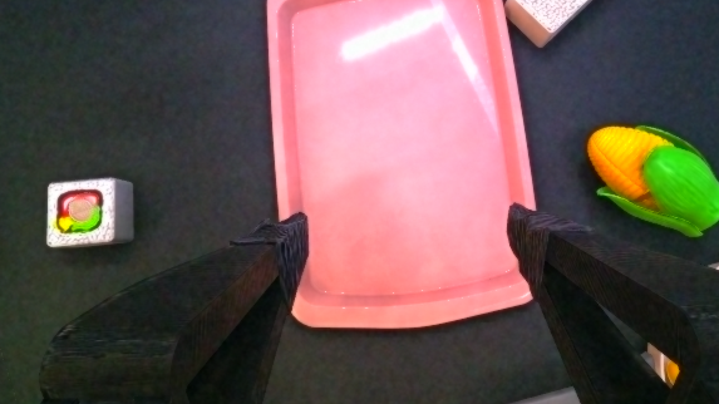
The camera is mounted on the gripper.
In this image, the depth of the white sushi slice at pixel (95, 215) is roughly 0.268m.
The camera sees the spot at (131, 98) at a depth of 0.297m.
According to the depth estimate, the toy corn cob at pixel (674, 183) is 0.221m from the camera.
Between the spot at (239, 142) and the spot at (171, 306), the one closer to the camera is the spot at (171, 306).
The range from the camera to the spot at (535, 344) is 0.261m.
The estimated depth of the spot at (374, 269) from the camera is 0.271m.
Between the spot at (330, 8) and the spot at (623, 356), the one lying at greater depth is the spot at (330, 8).
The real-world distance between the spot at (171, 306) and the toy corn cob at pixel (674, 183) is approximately 0.242m.
